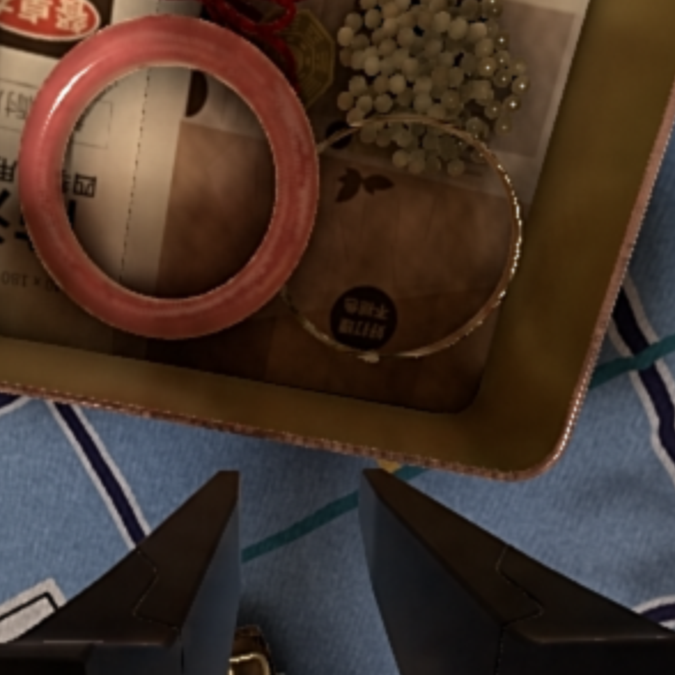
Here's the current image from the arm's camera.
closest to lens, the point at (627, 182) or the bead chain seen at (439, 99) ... the point at (627, 182)
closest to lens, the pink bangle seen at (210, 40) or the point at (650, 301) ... the pink bangle seen at (210, 40)
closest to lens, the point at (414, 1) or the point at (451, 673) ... the point at (451, 673)
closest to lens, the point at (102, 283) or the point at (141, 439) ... the point at (102, 283)
